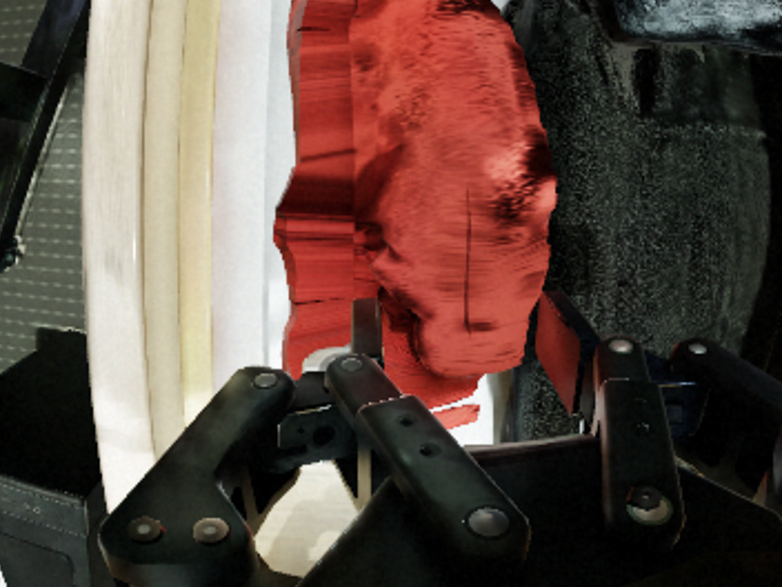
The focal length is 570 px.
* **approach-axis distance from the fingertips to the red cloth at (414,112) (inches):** 3.7
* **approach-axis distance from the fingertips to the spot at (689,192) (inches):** 3.3
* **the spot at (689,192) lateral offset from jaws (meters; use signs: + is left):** -0.133
